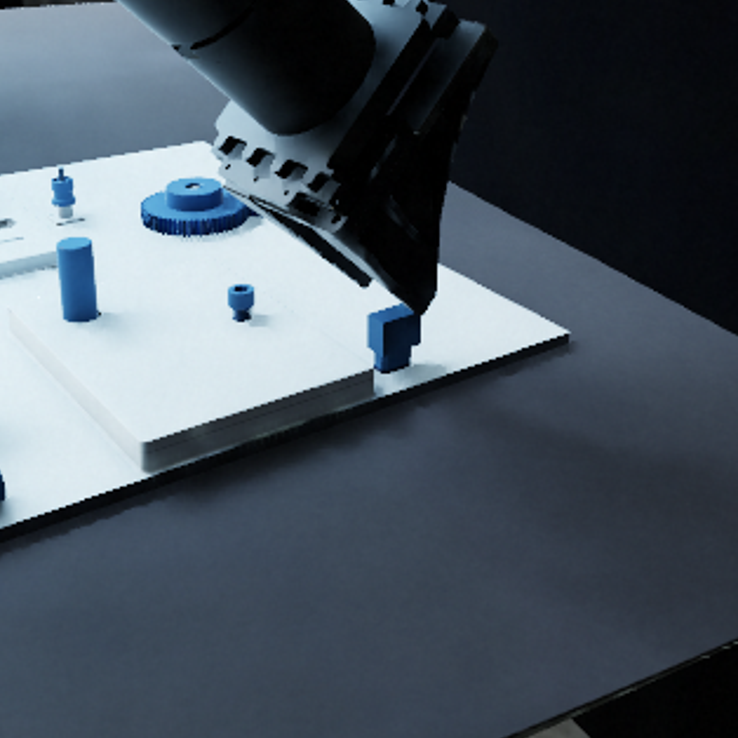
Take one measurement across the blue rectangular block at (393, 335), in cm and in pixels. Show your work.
True size ≈ 2.9 cm
Edge pixels: (393, 306), (393, 371)
Size in the image = 371 - 306 = 65 px
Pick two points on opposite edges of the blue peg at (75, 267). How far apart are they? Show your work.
True size ≈ 3.8 cm
Edge pixels: (73, 237), (80, 321)
Size in the image = sqrt((80 - 73)^2 + (321 - 237)^2) = 84 px
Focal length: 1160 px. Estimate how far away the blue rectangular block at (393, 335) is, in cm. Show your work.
Depth = focal length * true size / size in the image = 1160 * 2.9 / 65 = 51.8 cm
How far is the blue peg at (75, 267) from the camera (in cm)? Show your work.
Depth = focal length * true size / size in the image = 1160 * 3.8 / 84 = 52.5 cm
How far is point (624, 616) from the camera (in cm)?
37.6
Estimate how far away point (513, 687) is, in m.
0.345
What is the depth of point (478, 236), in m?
0.694
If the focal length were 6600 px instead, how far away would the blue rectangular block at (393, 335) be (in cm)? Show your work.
Depth = focal length * true size / size in the image = 6600 * 2.9 / 65 = 294.5 cm
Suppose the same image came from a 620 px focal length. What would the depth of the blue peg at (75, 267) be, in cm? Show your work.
Depth = focal length * true size / size in the image = 620 * 3.8 / 84 = 28.0 cm
